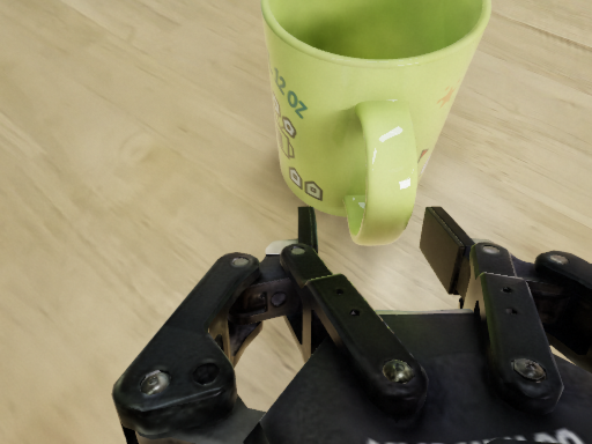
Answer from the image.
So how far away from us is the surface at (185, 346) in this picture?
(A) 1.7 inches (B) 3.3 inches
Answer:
B
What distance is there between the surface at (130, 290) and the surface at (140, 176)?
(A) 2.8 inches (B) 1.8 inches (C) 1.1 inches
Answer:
A
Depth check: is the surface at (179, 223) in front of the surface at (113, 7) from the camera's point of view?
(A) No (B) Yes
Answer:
B
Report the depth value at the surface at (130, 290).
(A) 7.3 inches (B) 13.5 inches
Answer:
A
